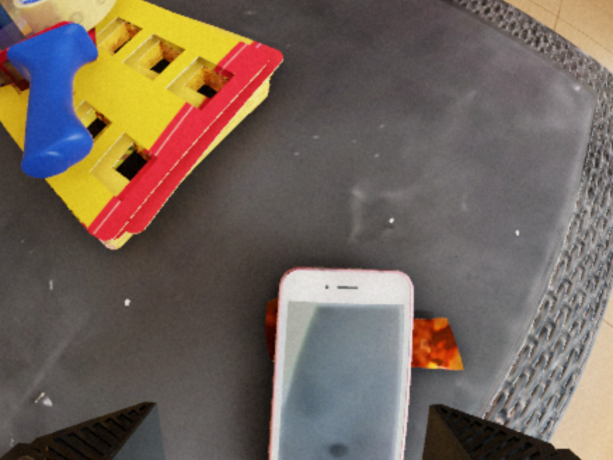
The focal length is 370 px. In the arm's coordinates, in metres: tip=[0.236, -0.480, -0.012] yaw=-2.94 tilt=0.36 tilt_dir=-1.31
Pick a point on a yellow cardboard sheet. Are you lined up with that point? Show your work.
Yellow cardboard sheet: pixel (108, 87)
Spot straight below the gripper: (297, 404)
Offset right in the image ≈ -0.139 m
Offset up in the image ≈ 0.196 m
Image right, in the arm's axes = (cos(yaw), sin(yaw)) = (cos(-2.94), sin(-2.94)) = (-0.980, -0.200)
Image up, in the arm's axes = (-sin(yaw), cos(yaw)) = (0.200, -0.980)
Move = offset right × image right + offset up × image up = -0.139 × (-0.980, -0.200) + 0.196 × (0.200, -0.980) = (0.175, -0.164) m
Target = tip + move = (0.236, -0.480) + (0.175, -0.164) = (0.411, -0.644) m
Distance to move = √(0.175² + (-0.164)²) = 0.240 m
Lined up (within 0.02 m)? 0.240 ≥ 0.02, so no
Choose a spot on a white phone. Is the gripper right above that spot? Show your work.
White phone: pixel (348, 327)
Spot straight below the gripper: (297, 404)
Offset right in the image ≈ 0.026 m
Offset up in the image ≈ 0.040 m
Image right, in the arm's axes = (cos(yaw), sin(yaw)) = (cos(-2.94), sin(-2.94)) = (-0.980, -0.200)
Image up, in the arm's axes = (-sin(yaw), cos(yaw)) = (0.200, -0.980)
Move = offset right × image right + offset up × image up = 0.026 × (-0.980, -0.200) + 0.040 × (0.200, -0.980) = (-0.017, -0.044) m
Target = tip + move = (0.236, -0.480) + (-0.017, -0.044) = (0.219, -0.524) m
Distance to move = √((-0.017)² + (-0.044)²) = 0.047 m
Lined up (within 0.02 m)? 0.047 ≥ 0.02, so no
